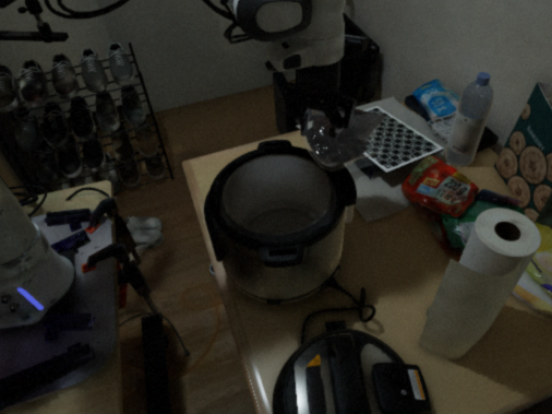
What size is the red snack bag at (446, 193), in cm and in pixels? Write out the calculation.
Actual size ≈ 16.8 cm
Edges: (412, 171), (466, 207)
Size in the image = √((466 - 412)² + (207 - 171)²) = 65 px
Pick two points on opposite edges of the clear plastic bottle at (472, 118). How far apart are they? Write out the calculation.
Actual size ≈ 7.6 cm
Edges: (456, 113), (485, 123)
Size in the image = √((485 - 456)² + (123 - 113)²) = 31 px
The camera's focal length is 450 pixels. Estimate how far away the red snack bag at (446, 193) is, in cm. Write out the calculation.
Distance = focal length · actual size / size in the image = 450 · 16.8 / 65 = 116.3 cm
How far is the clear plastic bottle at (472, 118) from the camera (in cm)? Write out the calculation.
Distance = focal length · actual size / size in the image = 450 · 7.6 / 31 = 110.3 cm
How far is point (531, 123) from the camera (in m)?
1.076
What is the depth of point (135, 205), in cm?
222.7
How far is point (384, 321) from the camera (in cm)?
93.7
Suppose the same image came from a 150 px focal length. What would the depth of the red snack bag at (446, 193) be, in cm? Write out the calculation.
Distance = focal length · actual size / size in the image = 150 · 16.8 / 65 = 38.8 cm
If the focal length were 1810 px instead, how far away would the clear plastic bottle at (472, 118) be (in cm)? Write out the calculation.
Distance = focal length · actual size / size in the image = 1810 · 7.6 / 31 = 443.7 cm
